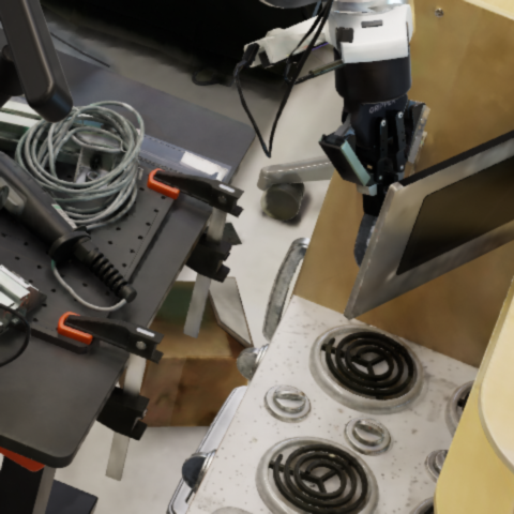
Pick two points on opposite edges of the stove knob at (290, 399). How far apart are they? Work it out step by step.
True size ≈ 3.7 cm
Endpoints: (274, 391), (304, 406)
Size in the image = √((304 − 274)² + (406 − 391)²) = 34 px
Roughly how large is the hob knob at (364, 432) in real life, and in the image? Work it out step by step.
True size ≈ 3.6 cm
Endpoints: (352, 432), (385, 432)
Size in the image = 385 − 352 = 33 px
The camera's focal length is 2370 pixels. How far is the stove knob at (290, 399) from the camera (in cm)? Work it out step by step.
Depth = focal length × true size ÷ size in the image = 2370 × 3.7 ÷ 34 = 257.9 cm
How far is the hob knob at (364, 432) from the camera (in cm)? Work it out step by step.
Depth = focal length × true size ÷ size in the image = 2370 × 3.6 ÷ 33 = 258.5 cm
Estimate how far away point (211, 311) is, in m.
3.335
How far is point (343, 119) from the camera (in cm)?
228.4
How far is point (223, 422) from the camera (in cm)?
275.7
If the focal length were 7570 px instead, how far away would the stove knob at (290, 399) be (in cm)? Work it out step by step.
Depth = focal length × true size ÷ size in the image = 7570 × 3.7 ÷ 34 = 823.8 cm
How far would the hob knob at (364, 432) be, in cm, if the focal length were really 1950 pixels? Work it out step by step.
Depth = focal length × true size ÷ size in the image = 1950 × 3.6 ÷ 33 = 212.7 cm
